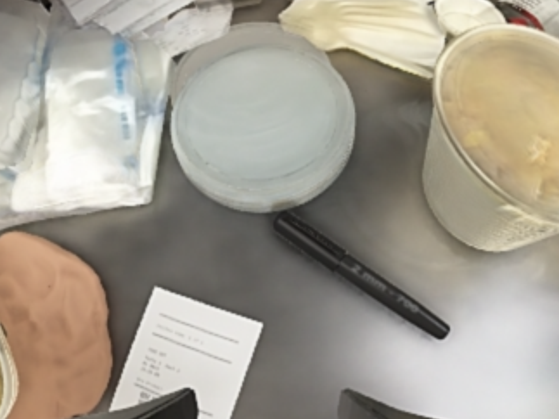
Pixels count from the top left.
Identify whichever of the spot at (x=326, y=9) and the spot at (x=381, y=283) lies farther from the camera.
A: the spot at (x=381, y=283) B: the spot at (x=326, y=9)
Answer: B
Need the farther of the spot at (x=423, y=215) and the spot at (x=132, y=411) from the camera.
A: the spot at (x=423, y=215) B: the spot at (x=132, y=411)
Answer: A
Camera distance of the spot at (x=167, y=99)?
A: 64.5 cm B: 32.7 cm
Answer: B
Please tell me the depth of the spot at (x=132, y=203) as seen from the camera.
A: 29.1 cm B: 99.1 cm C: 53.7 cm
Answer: A
